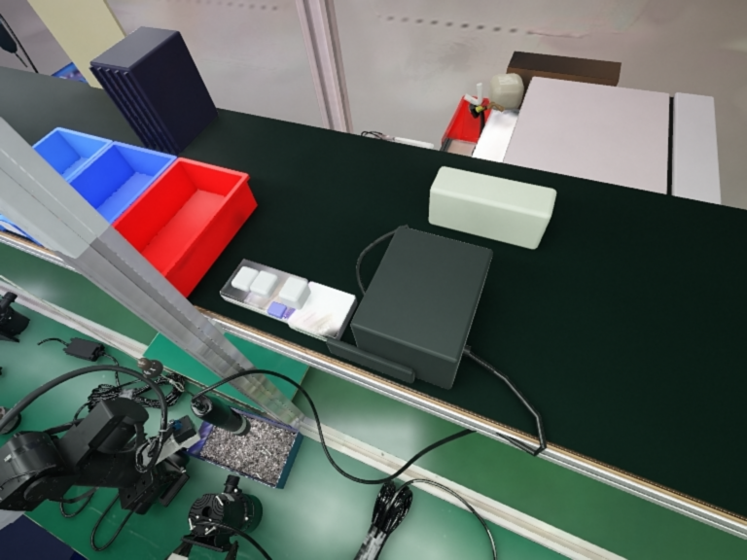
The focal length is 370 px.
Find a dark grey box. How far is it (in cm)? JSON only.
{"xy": [411, 310], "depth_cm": 36.3}
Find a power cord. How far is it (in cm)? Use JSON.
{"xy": [454, 436], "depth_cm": 46.5}
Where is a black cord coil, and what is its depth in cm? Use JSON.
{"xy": [371, 546], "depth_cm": 72.2}
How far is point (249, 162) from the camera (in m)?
0.640
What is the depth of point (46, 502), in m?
0.856
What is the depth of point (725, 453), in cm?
34.8
